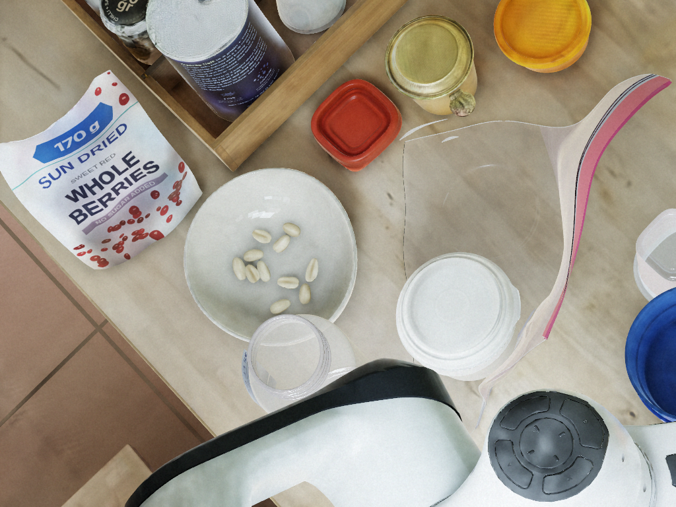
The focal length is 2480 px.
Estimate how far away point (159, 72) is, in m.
2.096
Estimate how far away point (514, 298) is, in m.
1.916
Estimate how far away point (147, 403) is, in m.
3.041
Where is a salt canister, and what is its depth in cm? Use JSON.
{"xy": [264, 54], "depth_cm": 202.3}
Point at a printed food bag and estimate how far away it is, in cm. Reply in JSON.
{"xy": [98, 197], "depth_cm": 202.0}
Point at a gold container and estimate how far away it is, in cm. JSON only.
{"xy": [445, 58], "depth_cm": 199.9}
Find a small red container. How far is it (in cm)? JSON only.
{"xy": [343, 121], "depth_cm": 207.8}
